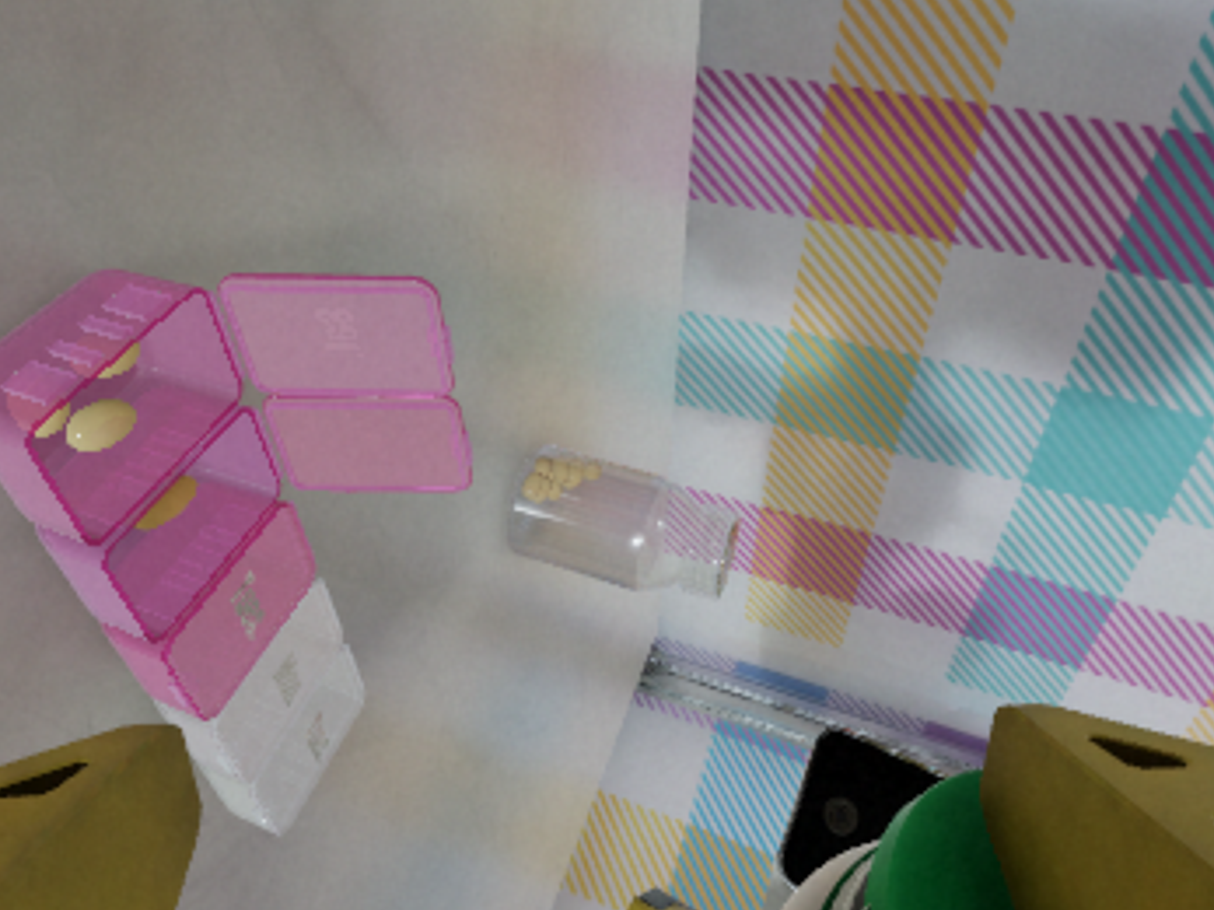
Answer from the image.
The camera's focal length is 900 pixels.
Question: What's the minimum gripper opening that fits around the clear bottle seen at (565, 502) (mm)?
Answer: Approx. 50 mm.

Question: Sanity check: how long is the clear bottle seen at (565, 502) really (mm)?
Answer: Approx. 77 mm.

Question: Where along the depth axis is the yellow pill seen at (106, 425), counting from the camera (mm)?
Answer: Approx. 155 mm.

